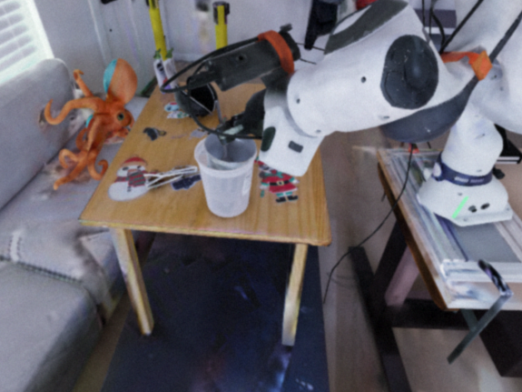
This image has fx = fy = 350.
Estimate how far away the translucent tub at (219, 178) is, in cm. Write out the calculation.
Physical size ≈ 9.8 cm
Edges: (200, 175), (251, 183)
Size in pixels = √((251 - 200)² + (183 - 175)²) = 52 px
Depth = focal length · physical size / size in pixels = 350 · 9.8 / 52 = 66.0 cm
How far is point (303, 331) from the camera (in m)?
1.038
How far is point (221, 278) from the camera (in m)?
1.185
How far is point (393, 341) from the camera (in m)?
1.294
